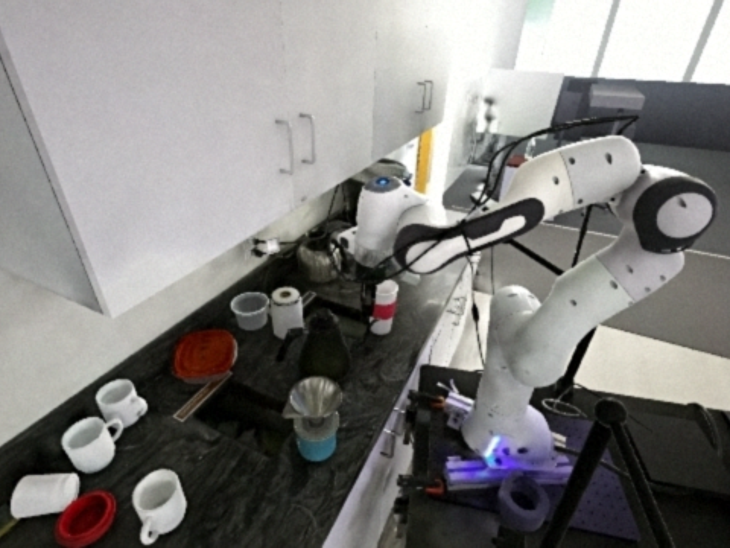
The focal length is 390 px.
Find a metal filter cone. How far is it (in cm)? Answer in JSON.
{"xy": [323, 404], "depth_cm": 84.7}
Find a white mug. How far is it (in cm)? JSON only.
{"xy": [166, 498], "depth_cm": 78.0}
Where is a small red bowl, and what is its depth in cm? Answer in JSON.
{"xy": [99, 507], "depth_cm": 76.4}
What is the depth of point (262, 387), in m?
1.040
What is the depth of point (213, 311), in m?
1.202
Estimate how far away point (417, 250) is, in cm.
67.3
